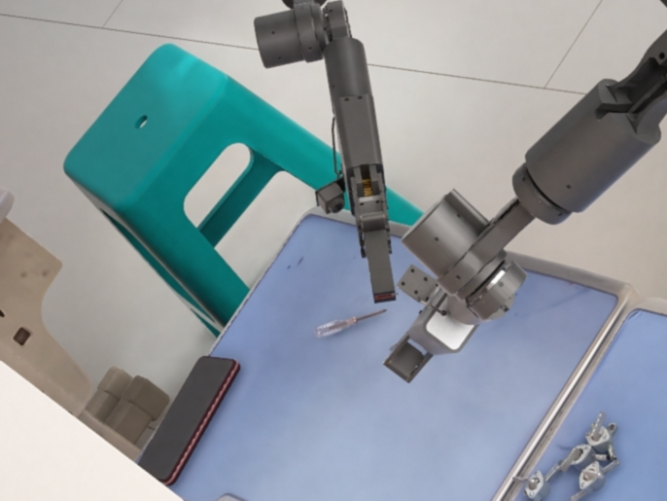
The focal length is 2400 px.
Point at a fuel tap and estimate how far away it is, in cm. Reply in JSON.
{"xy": [595, 435], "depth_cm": 225.0}
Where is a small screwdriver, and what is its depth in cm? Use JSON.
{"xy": [325, 328], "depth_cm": 265.5}
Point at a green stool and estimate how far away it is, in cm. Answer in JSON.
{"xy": [149, 165], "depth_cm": 382.8}
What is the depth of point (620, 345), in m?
2.333
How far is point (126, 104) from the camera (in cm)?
401.1
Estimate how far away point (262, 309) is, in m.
2.789
